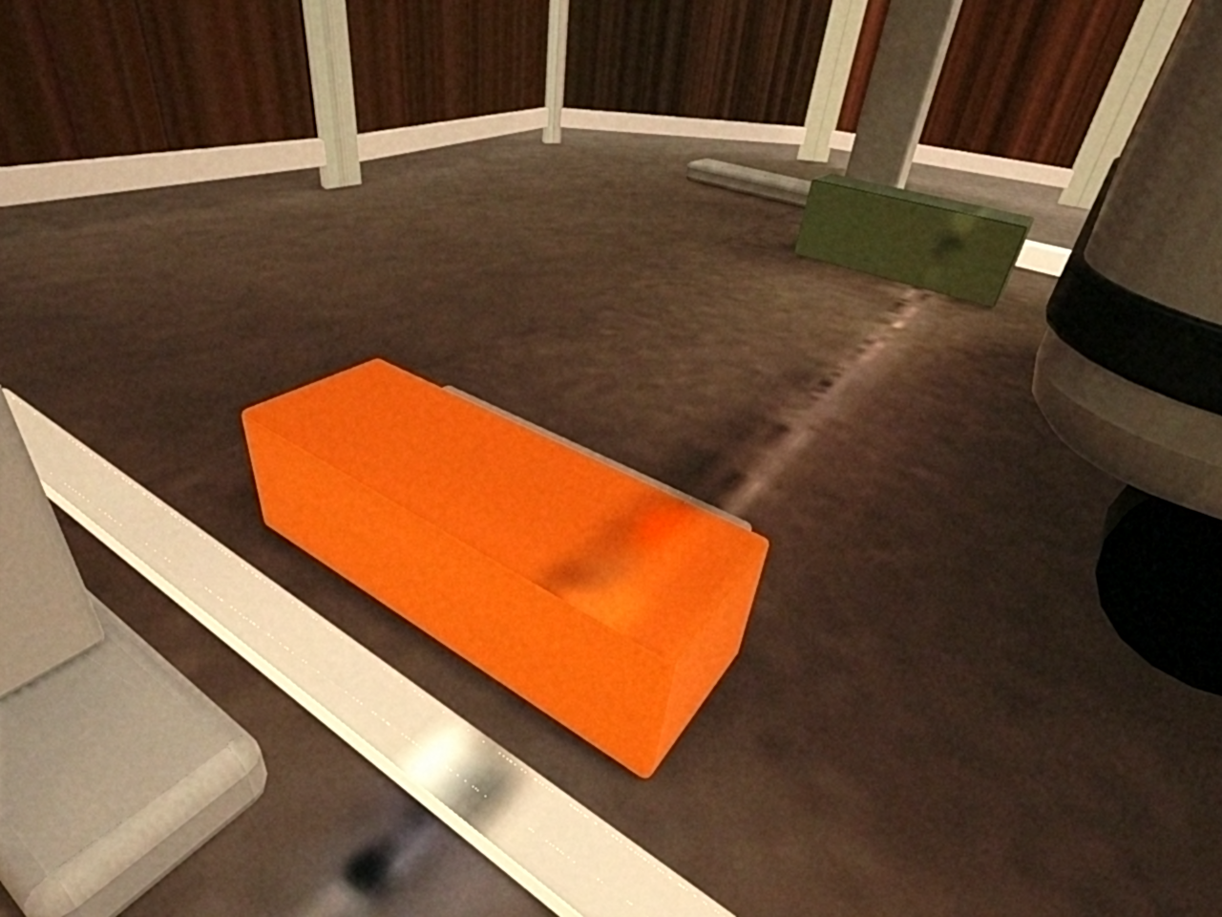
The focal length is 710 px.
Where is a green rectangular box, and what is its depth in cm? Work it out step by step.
Position in the image: (888, 215)
Edges: (803, 211), (1015, 263)
Apparent size = sqrt((1015 - 803)^2 + (263 - 211)^2) = 218 px
Actual size: about 24.1 cm
Distance = focal length * actual size / apparent size = 710 * 24.1 / 218 = 78.5 cm
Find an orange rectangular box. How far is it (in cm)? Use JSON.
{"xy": [365, 468], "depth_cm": 30.8}
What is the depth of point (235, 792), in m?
0.238
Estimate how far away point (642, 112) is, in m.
1.371
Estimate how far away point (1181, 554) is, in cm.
31.9
